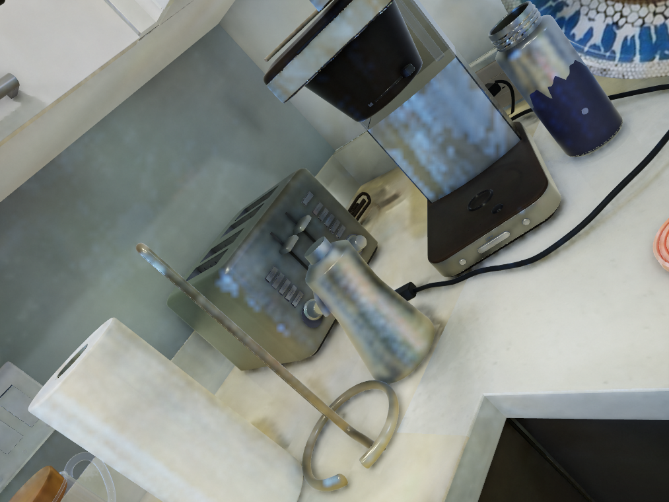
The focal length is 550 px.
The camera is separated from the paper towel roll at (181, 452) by 53.8 cm.
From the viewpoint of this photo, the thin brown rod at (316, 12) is 62.1 cm away.
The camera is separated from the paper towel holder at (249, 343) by 55.2 cm.
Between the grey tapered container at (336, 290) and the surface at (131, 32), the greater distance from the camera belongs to the surface at (131, 32).
